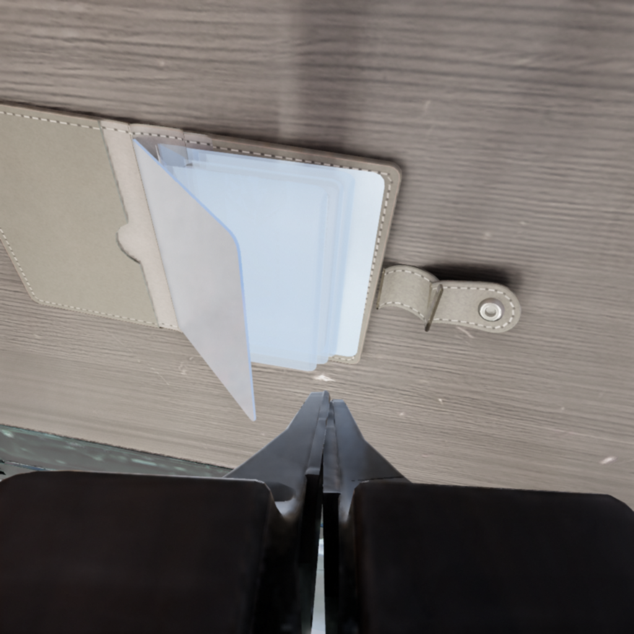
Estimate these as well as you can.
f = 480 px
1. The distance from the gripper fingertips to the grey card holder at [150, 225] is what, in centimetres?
Around 10.1 centimetres to the grey card holder at [150, 225].
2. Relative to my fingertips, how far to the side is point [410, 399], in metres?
My estimate is 0.041 metres right.
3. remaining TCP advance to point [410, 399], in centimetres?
Close to 5.8 centimetres.
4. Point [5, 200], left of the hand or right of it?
Left for point [5, 200].
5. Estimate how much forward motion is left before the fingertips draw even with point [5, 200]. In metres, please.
That'd be 0.078 metres.
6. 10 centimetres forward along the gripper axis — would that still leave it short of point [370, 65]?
No.
